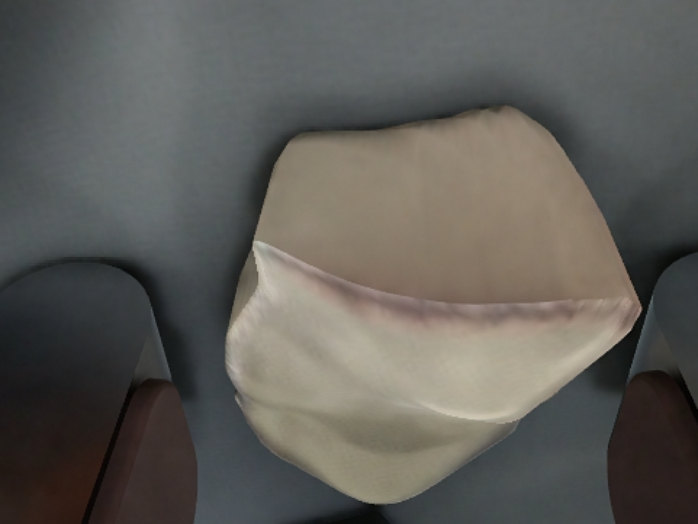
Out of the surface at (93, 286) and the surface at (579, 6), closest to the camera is the surface at (579, 6).
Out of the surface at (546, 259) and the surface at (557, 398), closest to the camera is the surface at (546, 259).
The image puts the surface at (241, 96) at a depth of 97 mm.
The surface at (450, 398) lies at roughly 85 mm from the camera.
